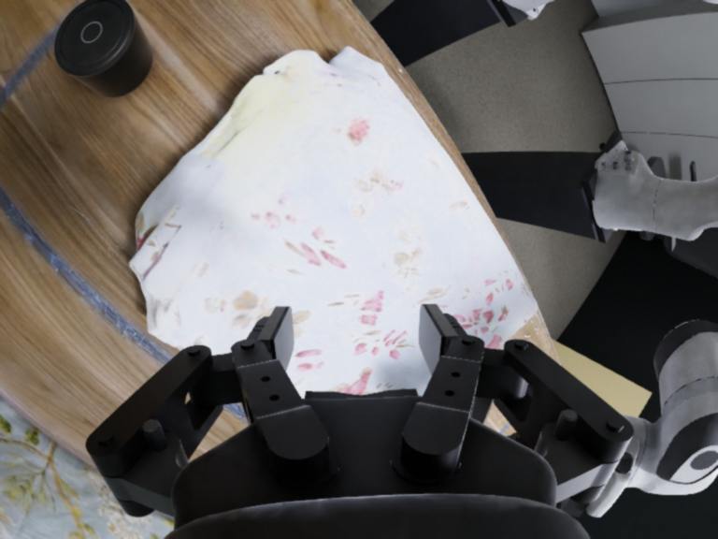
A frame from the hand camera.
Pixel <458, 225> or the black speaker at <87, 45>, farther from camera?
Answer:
Pixel <458, 225>
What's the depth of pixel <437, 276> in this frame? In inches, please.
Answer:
Roughly 16.0 inches
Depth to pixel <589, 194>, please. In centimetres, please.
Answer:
Roughly 56.8 centimetres
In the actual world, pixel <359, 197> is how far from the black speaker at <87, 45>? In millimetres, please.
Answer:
Roughly 302 millimetres
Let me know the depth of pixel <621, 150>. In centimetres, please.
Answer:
Roughly 57.5 centimetres
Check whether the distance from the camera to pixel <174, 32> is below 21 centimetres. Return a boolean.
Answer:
False
